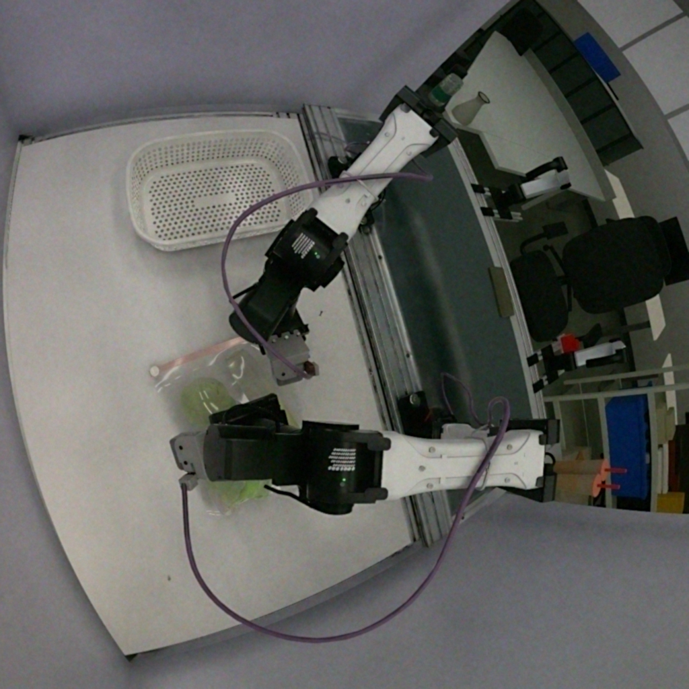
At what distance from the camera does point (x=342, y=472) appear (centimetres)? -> 28.2
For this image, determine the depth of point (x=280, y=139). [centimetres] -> 63.9
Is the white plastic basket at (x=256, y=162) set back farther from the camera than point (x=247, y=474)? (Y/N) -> Y
